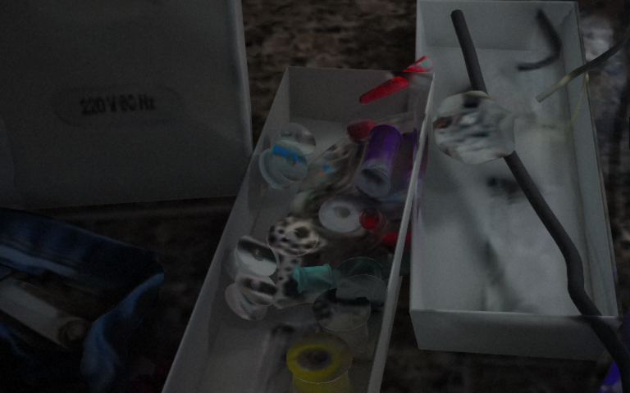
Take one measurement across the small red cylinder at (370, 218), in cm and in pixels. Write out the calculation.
Actual size ≈ 1.1 cm
Edges: (361, 212), (384, 228)
Apparent size = √((384 − 361)² + (228 − 212)²) = 28 px
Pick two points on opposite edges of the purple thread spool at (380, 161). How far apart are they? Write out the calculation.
Actual size ≈ 1.3 cm
Edges: (364, 156), (393, 165)
Apparent size = √((393 − 364)² + (165 − 156)²) = 30 px
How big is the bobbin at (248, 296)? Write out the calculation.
Actual size ≈ 1.9 cm
Edges: (237, 315), (262, 276)
Apparent size = √((262 − 237)² + (315 − 276)²) = 46 px
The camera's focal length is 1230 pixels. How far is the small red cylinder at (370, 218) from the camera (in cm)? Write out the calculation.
Distance from the camera = focal length × actual size / apparent size = 1230 × 1.1 / 28 = 48.3 cm
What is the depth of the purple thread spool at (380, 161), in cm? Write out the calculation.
Distance from the camera = focal length × actual size / apparent size = 1230 × 1.3 / 30 = 53.3 cm
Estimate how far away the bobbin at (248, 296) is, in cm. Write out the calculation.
Distance from the camera = focal length × actual size / apparent size = 1230 × 1.9 / 46 = 50.8 cm
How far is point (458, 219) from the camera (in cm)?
54.3
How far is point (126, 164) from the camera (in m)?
0.524
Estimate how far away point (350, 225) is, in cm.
50.4
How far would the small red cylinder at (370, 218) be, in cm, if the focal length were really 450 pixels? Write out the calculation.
Distance from the camera = focal length × actual size / apparent size = 450 × 1.1 / 28 = 17.7 cm
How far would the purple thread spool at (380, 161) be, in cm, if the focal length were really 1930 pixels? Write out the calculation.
Distance from the camera = focal length × actual size / apparent size = 1930 × 1.3 / 30 = 83.6 cm
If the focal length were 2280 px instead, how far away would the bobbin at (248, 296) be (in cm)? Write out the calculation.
Distance from the camera = focal length × actual size / apparent size = 2280 × 1.9 / 46 = 94.2 cm
